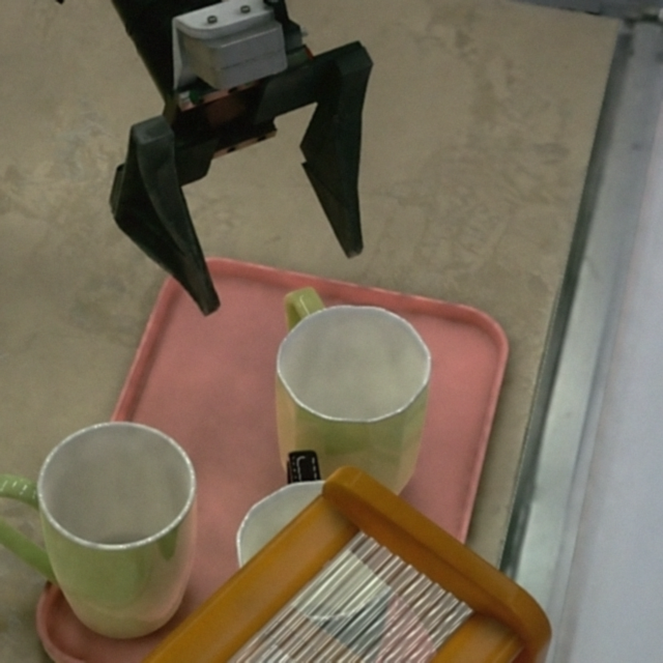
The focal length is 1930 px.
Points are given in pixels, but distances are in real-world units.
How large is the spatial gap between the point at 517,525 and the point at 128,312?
0.281 meters

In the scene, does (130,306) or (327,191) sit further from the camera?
(130,306)

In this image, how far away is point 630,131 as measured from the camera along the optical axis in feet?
4.477

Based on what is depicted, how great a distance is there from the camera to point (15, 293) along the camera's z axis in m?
1.225

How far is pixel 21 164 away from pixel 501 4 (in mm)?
380

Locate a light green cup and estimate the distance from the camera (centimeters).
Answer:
[118, 561], 98.0 centimeters

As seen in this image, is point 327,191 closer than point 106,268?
Yes

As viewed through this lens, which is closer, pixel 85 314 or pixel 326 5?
pixel 85 314

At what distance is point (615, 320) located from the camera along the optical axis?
4.090 feet

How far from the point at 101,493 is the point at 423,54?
1.566ft

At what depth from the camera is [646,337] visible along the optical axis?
55.7 cm

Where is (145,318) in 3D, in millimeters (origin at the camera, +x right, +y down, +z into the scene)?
(-117, -8, 1214)

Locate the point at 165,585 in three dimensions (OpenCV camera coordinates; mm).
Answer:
(-88, 134, 1014)

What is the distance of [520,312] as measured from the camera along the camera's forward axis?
122.7 centimetres

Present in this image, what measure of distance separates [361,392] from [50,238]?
0.263 m

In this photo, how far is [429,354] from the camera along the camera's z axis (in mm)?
1047

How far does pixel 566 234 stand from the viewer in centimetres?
127.3

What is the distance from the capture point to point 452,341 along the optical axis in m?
1.203
